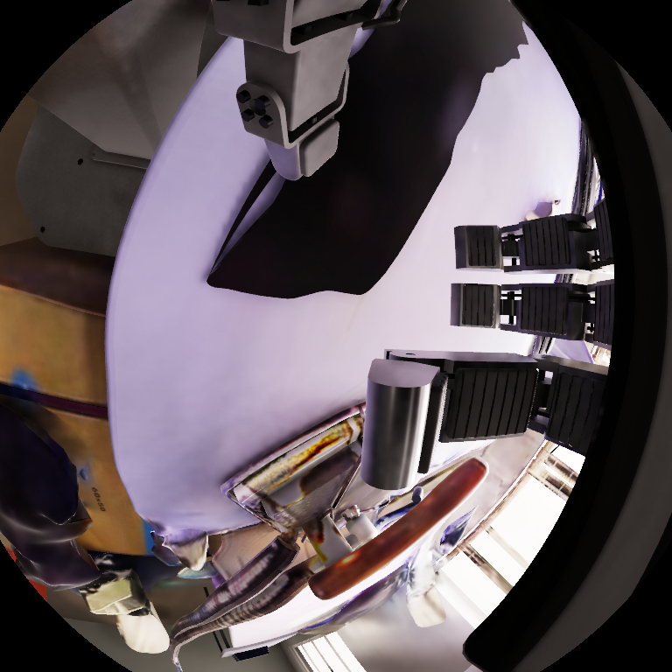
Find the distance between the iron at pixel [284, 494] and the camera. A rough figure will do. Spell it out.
Seven inches
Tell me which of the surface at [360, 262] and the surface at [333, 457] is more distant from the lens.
The surface at [333, 457]
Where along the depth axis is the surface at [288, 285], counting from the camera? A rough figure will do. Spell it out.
Six inches
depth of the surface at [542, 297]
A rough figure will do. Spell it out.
Four inches
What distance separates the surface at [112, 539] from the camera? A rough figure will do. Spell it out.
Fifteen inches
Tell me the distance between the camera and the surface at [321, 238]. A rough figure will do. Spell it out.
Six inches
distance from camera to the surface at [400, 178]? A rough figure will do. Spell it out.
Six inches
